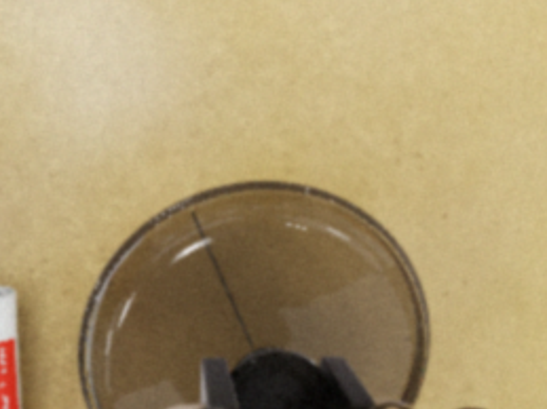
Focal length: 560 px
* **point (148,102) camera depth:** 20.2cm
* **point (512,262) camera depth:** 23.6cm
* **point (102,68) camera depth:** 19.8cm
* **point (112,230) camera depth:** 20.6cm
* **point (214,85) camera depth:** 20.6cm
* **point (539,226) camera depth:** 23.6cm
